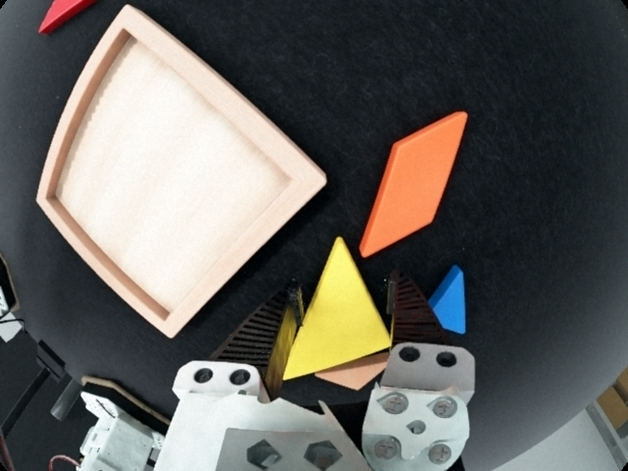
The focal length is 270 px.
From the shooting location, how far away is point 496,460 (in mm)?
297

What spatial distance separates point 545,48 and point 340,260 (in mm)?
155

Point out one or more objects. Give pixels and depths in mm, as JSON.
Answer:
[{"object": "wooden tray", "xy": [164, 125], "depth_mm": 93}]

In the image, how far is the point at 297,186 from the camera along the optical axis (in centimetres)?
9.5

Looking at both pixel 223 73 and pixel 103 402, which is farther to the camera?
pixel 103 402

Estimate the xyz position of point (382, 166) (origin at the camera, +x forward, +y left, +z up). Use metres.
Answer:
(0.104, -0.028, 0.028)

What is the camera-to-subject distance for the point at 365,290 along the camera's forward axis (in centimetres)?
11.8

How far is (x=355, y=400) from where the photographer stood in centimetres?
16.7

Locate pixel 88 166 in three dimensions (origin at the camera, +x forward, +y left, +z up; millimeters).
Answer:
(99, 115, 35)

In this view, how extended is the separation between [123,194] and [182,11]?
90 mm

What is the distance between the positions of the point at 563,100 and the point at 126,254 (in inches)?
9.84

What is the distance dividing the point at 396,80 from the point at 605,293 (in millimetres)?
270

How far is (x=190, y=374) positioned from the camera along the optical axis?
64mm

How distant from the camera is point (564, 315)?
141 millimetres

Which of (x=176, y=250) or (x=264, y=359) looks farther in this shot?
(x=176, y=250)

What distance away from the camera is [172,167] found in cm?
10.1

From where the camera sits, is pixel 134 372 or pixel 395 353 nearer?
pixel 395 353

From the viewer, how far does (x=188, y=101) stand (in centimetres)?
9.0
